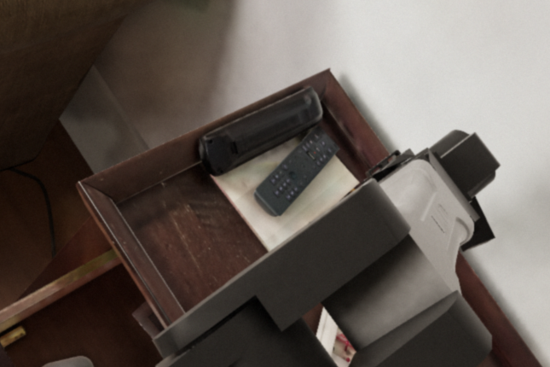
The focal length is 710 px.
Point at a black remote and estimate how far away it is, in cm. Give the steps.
Position in the image: (275, 203)
Edges: (282, 160), (308, 184)
Size in pixels = sqrt((308 - 282)^2 + (184 - 160)^2) = 35 px
Real size ≈ 4.3 cm
Depth = focal length * real size / size in pixels = 710 * 4.3 / 35 = 87.2 cm
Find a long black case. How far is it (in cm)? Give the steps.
Position in the image: (224, 158)
Edges: (251, 112), (270, 150)
Size in pixels = sqrt((270 - 251)^2 + (150 - 112)^2) = 42 px
Real size ≈ 5.1 cm
Depth = focal length * real size / size in pixels = 710 * 5.1 / 42 = 86.2 cm
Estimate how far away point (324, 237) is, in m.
0.304
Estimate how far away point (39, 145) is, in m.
1.354
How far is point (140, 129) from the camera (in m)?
1.376
